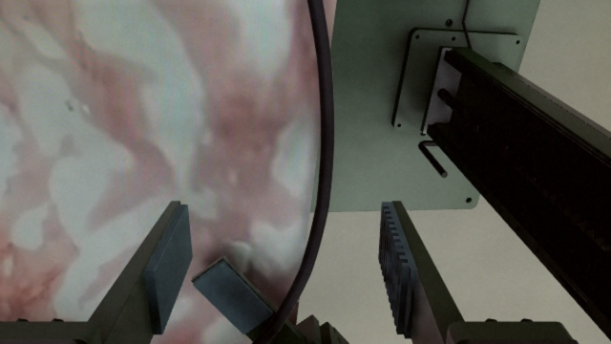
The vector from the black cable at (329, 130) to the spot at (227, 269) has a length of 4 in.
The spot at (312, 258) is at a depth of 12 in.
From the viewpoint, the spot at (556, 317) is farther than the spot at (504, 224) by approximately 9 in.
